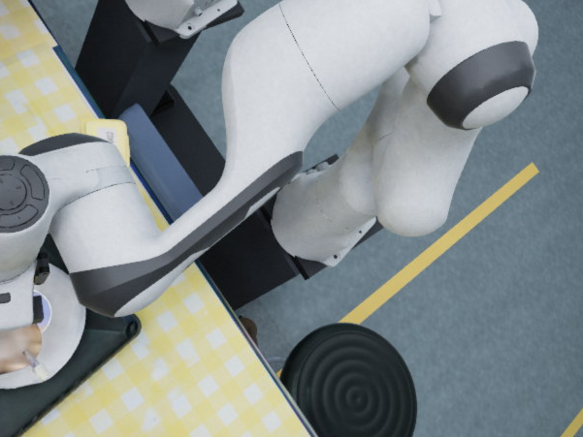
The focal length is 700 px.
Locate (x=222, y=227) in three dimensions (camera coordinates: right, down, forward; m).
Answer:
(-0.063, 0.008, 0.644)

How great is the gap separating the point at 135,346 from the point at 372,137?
0.483m

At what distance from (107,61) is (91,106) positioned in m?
0.280

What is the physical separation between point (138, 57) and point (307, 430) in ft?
2.449

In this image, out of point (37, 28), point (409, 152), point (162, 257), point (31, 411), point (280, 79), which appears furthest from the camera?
point (37, 28)

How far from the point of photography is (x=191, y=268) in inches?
45.82

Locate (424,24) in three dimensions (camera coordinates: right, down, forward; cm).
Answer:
(11.3, -16.5, 60.2)

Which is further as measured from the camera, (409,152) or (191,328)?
(191,328)

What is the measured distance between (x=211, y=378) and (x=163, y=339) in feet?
0.329

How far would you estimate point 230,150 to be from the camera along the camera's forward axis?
2.060 feet

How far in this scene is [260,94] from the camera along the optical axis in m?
0.605

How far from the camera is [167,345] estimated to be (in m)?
1.105

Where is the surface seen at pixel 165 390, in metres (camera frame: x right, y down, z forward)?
(-0.196, 0.268, 1.081)

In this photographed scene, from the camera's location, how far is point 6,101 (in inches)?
44.02

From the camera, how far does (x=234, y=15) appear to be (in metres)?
1.362

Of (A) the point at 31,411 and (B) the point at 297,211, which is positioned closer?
(A) the point at 31,411

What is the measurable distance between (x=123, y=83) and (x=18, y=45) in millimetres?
283

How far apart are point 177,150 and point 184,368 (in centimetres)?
98.5

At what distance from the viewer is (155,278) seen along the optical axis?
65.4 centimetres

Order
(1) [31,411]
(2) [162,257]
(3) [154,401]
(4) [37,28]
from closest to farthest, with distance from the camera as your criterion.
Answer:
(2) [162,257], (1) [31,411], (3) [154,401], (4) [37,28]

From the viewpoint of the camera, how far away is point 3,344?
2.808ft

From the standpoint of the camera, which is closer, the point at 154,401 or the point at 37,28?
the point at 154,401

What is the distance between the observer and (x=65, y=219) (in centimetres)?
65.4
